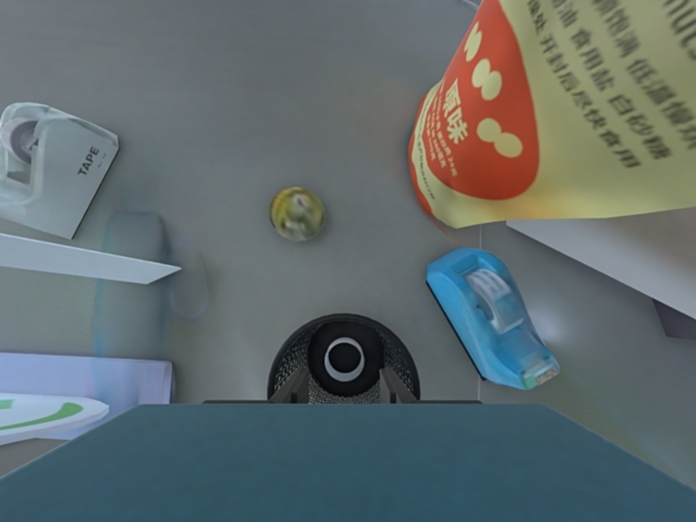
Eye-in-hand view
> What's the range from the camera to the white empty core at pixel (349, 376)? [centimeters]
23.6cm
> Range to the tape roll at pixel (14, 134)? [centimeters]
21.8cm
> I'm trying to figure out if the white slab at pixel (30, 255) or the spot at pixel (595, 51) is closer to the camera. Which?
The spot at pixel (595, 51)
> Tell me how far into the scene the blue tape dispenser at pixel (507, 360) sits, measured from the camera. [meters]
0.210m
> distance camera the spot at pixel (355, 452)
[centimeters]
5.9cm
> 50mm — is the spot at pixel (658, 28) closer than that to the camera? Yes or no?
No
